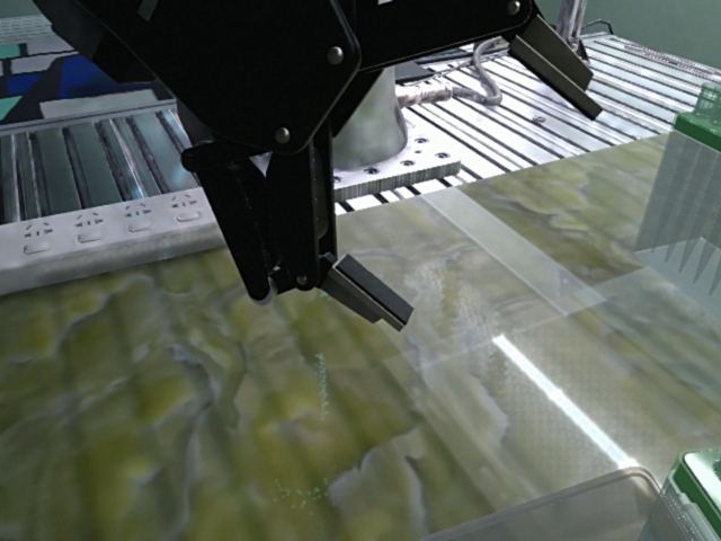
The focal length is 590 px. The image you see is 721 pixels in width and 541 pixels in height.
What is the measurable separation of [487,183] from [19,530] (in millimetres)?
523

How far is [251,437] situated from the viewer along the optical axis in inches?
14.65

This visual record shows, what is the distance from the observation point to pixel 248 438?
37.1 cm

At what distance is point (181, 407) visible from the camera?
0.391 meters

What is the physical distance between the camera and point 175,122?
30.91 inches

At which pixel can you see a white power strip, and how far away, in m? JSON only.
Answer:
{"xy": [37, 241], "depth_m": 0.499}

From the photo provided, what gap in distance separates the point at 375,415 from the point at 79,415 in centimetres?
19.4

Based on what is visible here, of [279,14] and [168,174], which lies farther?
[168,174]

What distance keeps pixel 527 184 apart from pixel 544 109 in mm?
235

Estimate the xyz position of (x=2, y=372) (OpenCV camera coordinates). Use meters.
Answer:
(-0.253, 0.072, 0.413)

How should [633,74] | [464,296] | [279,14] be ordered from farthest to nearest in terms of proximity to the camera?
[633,74]
[464,296]
[279,14]

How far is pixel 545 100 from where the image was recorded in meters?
0.863

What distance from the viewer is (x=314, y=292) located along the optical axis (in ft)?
1.617

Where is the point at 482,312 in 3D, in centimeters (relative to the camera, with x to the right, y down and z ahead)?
(9.7, 3.4, 47.5)

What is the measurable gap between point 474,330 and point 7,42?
1.503 m

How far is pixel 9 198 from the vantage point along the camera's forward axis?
614 millimetres

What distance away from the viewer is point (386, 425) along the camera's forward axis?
382mm

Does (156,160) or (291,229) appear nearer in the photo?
(291,229)
